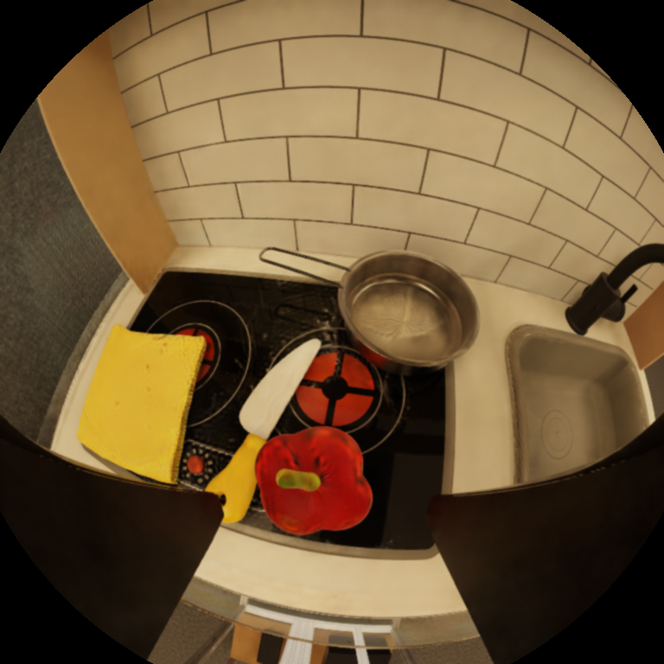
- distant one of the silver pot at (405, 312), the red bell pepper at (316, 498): the silver pot
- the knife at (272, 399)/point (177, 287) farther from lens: point (177, 287)
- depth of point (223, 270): 22.0 cm
